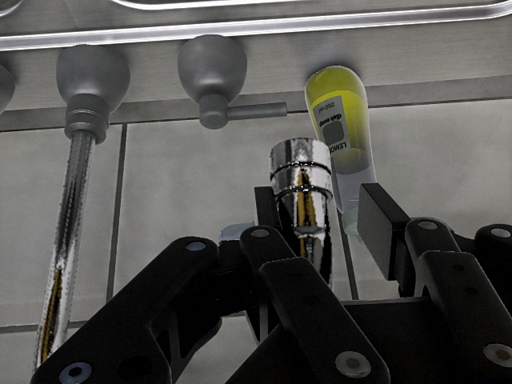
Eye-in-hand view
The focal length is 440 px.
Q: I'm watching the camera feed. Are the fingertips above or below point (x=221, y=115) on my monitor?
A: Below
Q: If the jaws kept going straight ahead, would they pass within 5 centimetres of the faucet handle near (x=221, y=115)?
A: Yes
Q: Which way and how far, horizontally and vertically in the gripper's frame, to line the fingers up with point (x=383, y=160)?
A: 11.3 centimetres right, then 5.9 centimetres down
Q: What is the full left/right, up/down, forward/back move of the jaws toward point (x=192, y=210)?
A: 6.9 centimetres left, then 9.4 centimetres down, then 21.1 centimetres forward
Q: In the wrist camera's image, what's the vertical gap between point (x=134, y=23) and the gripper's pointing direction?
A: 6.4 centimetres up
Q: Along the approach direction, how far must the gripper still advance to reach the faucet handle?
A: ~18.2 centimetres
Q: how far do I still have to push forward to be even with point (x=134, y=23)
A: ~22.2 centimetres
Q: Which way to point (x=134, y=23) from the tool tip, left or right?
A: Left
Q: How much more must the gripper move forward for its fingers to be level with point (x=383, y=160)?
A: ~23.8 centimetres
